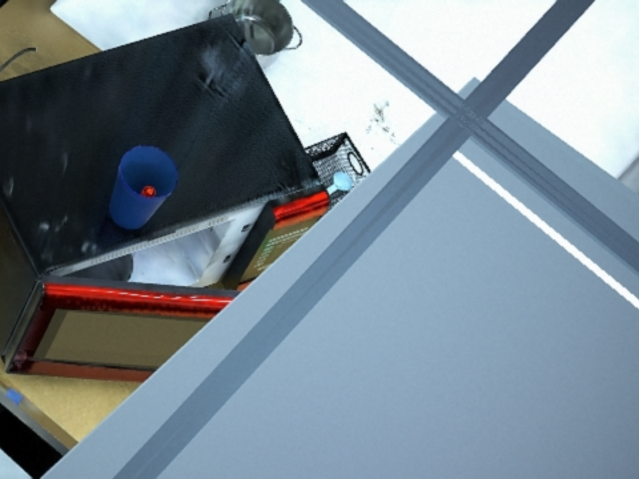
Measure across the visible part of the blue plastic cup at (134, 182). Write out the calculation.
Physical size ~ 8.0 cm
Edge pixels: (118, 169), (160, 204)
Apparent size = sqrt((160 - 118)**2 + (204 - 169)**2) = 55 px
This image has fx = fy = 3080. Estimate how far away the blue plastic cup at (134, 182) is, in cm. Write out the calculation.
Distance = focal length * physical size / apparent size = 3080 * 8.0 / 55 = 448.0 cm
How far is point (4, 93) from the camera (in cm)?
449.0
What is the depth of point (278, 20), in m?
5.015
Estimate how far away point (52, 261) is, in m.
4.382
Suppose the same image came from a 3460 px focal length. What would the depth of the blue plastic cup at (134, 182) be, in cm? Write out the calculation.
Distance = focal length * physical size / apparent size = 3460 * 8.0 / 55 = 503.3 cm
